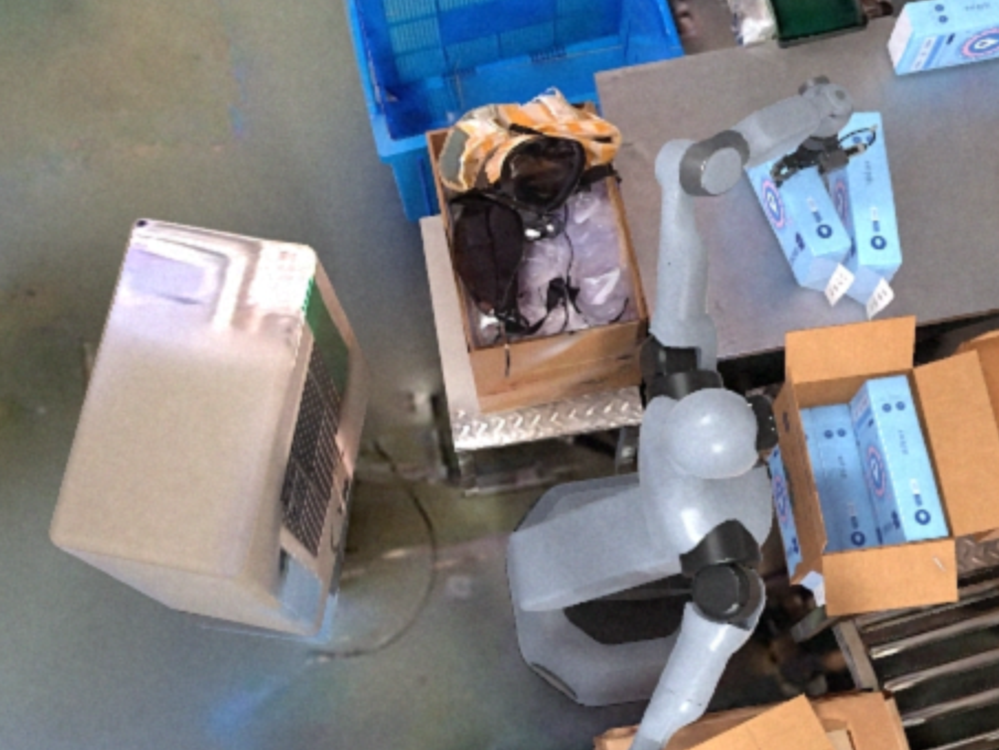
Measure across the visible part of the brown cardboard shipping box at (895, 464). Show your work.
True span: about 56.6 cm
Opposite edges: (878, 320), (912, 606)
Span in pixels = sqrt((912 - 878)^2 + (606 - 320)^2) = 288 px
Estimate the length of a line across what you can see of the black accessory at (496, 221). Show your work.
True span: about 35.6 cm
Opposite edges: (456, 271), (567, 136)
Span in pixels = sqrt((567 - 456)^2 + (271 - 136)^2) = 175 px
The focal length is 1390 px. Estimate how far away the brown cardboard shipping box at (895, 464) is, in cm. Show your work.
Distance from the camera = focal length * true span / span in pixels = 1390 * 56.6 / 288 = 273.2 cm
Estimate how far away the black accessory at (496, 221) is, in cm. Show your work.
Distance from the camera = focal length * true span / span in pixels = 1390 * 35.6 / 175 = 282.8 cm
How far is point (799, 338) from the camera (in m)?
2.78
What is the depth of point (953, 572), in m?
2.72
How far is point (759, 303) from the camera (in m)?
2.92
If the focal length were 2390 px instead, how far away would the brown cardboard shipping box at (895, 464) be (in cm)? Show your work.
Distance from the camera = focal length * true span / span in pixels = 2390 * 56.6 / 288 = 469.7 cm
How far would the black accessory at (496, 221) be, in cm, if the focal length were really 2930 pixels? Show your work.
Distance from the camera = focal length * true span / span in pixels = 2930 * 35.6 / 175 = 596.0 cm
